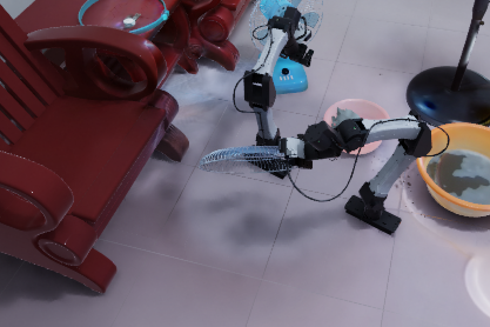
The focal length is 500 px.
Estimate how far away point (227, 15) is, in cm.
222.6
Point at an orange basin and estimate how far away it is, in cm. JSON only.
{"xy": [475, 185], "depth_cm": 187.6}
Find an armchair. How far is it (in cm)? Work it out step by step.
Location: (98, 137)
Edges: (86, 26), (86, 285)
Apparent size = 285 - 26 = 259 px
Actual size ≈ 85.2 cm
Depth = focal length * actual size / apparent size = 500 * 85.2 / 259 = 164.5 cm
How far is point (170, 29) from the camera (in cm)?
231.0
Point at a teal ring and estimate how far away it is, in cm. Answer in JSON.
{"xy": [138, 32], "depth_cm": 184.9}
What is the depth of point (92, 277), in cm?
158.0
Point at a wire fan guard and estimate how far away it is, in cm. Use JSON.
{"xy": [245, 152], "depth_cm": 166.0}
